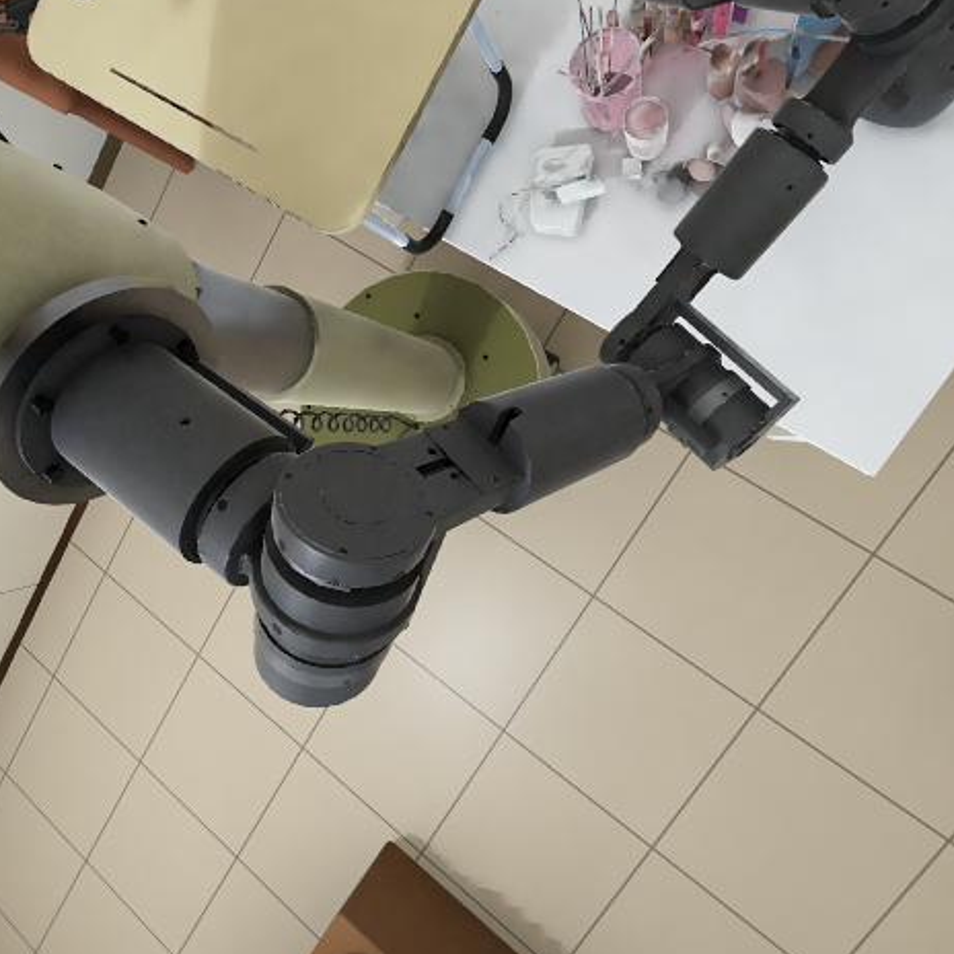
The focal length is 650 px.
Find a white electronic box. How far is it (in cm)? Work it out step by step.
Pixel: (554, 163)
Endpoints: (568, 145), (568, 235)
Apparent size = 235 − 145 = 90 px
Real size ≈ 11.8 cm
Distance from the camera = focal length × real size ÷ apparent size = 650 × 11.8 ÷ 90 = 85.2 cm
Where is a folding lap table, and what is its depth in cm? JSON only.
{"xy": [286, 38], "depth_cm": 74.3}
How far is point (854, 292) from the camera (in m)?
0.790
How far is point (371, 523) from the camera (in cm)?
32.0
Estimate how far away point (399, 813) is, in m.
1.842
